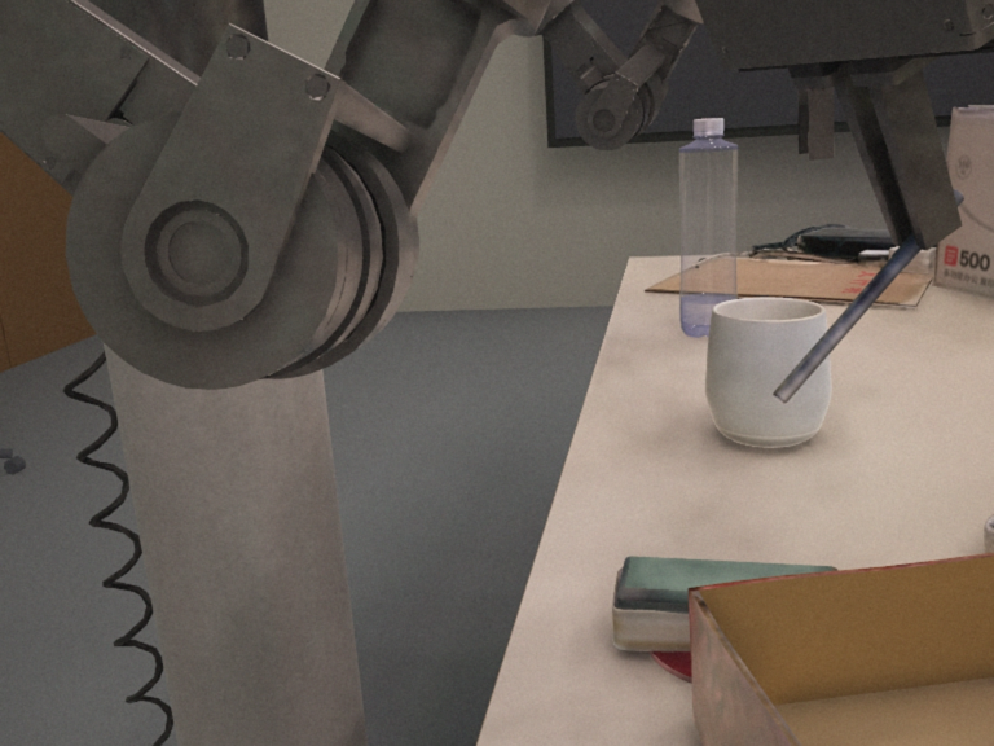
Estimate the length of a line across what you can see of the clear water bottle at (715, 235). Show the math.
Physical span ≈ 6.0 cm
Edges: (680, 235), (736, 235)
Span in the image = 736 - 680 = 56 px
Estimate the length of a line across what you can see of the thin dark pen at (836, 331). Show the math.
Physical span ≈ 10.3 cm
Edges: (776, 400), (916, 241)
Span in the image = sqrt((916 - 776)^2 + (400 - 241)^2) = 212 px
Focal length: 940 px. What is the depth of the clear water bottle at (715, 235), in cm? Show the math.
Depth = focal length * physical span / span in the image = 940 * 6.0 / 56 = 100.7 cm
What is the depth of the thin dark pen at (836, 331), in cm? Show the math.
Depth = focal length * physical span / span in the image = 940 * 10.3 / 212 = 45.7 cm
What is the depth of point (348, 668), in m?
0.792
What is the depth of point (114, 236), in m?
0.221
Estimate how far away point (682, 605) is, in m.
0.451
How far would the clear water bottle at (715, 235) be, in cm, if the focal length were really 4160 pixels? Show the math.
Depth = focal length * physical span / span in the image = 4160 * 6.0 / 56 = 445.7 cm
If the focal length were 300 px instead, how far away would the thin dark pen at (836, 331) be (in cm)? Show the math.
Depth = focal length * physical span / span in the image = 300 * 10.3 / 212 = 14.6 cm
